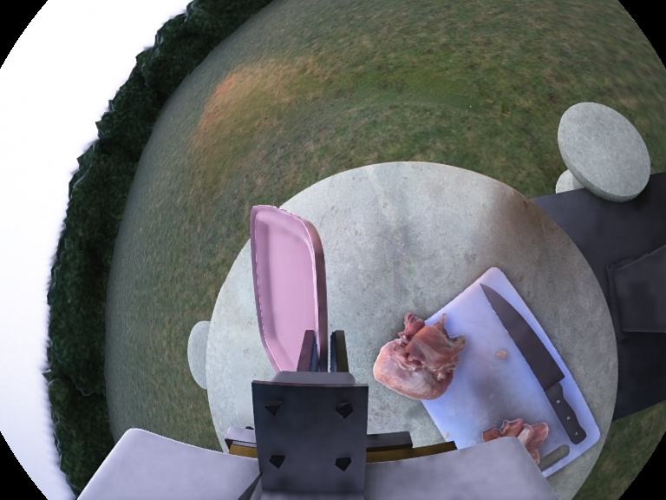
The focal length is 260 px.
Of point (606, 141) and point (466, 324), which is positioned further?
point (606, 141)

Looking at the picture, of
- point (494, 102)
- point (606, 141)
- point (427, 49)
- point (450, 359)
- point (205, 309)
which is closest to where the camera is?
point (450, 359)

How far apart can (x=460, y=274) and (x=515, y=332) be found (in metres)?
0.110

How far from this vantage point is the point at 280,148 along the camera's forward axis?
1.520 meters

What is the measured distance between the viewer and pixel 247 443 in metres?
0.070

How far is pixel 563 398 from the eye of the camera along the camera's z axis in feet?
0.627

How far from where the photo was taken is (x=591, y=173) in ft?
1.260

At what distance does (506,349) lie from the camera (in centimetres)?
26.3

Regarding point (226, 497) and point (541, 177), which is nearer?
point (226, 497)

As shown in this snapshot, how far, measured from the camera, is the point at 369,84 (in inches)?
49.87

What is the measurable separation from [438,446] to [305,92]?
1.903 m

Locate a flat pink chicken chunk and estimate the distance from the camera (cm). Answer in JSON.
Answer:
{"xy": [538, 440], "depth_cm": 19.2}

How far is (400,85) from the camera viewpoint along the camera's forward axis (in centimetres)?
115.2

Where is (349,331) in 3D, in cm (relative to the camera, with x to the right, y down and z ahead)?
(2.6, 12.6, 39.2)

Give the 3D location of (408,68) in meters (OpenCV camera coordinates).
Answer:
(0.412, -0.999, 1.154)

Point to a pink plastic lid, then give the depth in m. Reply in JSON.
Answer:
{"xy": [291, 273], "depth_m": 0.210}

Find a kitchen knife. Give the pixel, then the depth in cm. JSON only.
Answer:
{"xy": [553, 392], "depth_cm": 20.1}

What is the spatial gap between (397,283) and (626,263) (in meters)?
0.573

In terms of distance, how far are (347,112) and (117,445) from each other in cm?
150.1

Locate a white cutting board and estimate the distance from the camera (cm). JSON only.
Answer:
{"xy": [478, 393], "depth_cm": 26.5}

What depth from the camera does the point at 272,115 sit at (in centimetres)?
170.1
